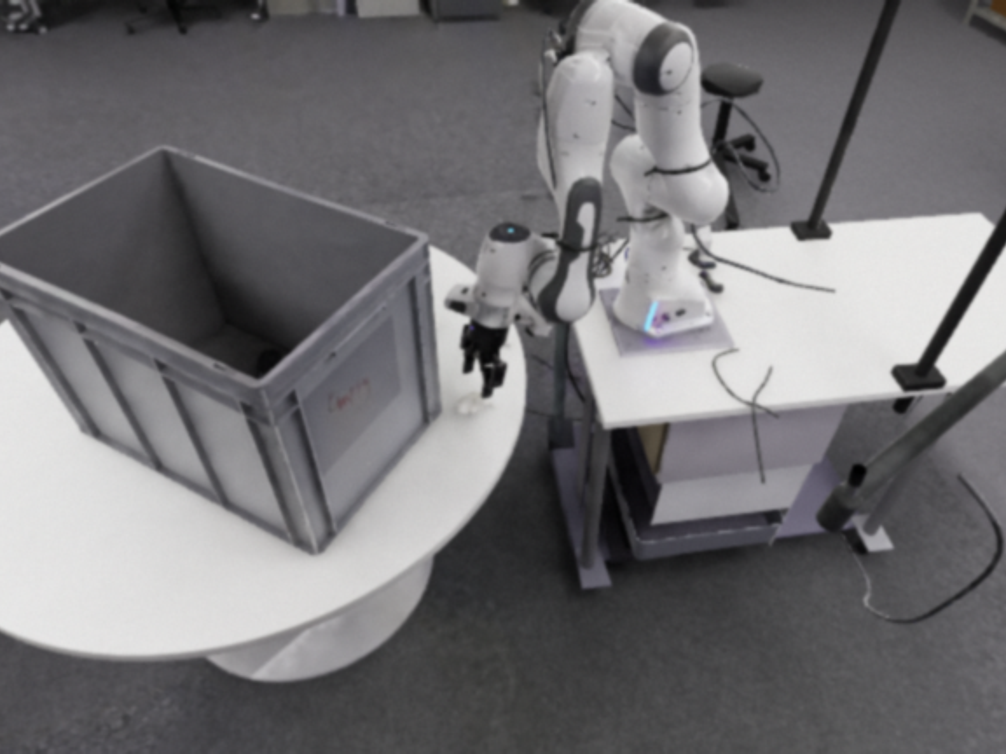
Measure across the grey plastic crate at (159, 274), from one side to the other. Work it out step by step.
Physical span ≈ 58.4 cm
Opposite edges: (133, 458), (281, 185)
Span in the image = √((281 - 133)² + (458 - 185)²) = 311 px
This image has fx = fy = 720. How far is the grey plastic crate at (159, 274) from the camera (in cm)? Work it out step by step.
Distance = focal length × physical span / span in the image = 720 × 58.4 / 311 = 135.2 cm
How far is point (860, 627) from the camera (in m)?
1.909
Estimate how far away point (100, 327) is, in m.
1.045
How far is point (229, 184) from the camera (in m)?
1.301
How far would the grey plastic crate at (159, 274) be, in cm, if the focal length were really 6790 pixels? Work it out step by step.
Distance = focal length × physical span / span in the image = 6790 × 58.4 / 311 = 1275.0 cm
